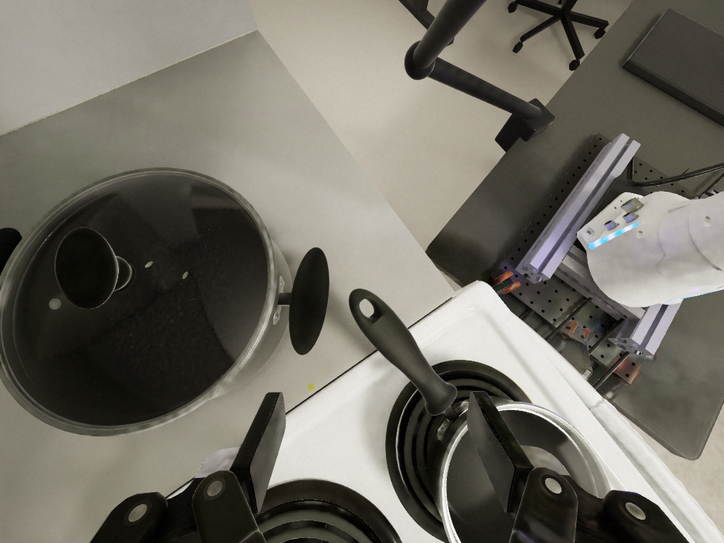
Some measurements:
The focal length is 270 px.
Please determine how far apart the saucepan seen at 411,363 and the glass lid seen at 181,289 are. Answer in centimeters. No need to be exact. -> 20cm.
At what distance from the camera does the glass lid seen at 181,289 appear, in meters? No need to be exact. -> 0.21m.
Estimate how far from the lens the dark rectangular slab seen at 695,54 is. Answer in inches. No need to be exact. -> 27in.
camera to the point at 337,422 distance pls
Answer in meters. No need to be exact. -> 0.31m.
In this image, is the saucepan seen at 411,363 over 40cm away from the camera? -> No.
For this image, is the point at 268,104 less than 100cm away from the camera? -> Yes.
